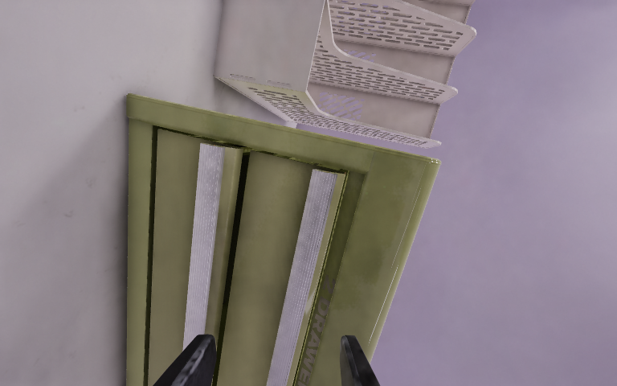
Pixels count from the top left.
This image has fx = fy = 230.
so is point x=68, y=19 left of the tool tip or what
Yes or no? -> yes
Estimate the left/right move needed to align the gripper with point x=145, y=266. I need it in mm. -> Should be 112 mm left.
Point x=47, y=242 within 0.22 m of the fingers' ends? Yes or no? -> yes
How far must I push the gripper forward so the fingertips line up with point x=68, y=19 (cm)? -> About 4.2 cm, forward only.
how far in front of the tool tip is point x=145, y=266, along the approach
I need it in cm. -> Roughly 8.6 cm.
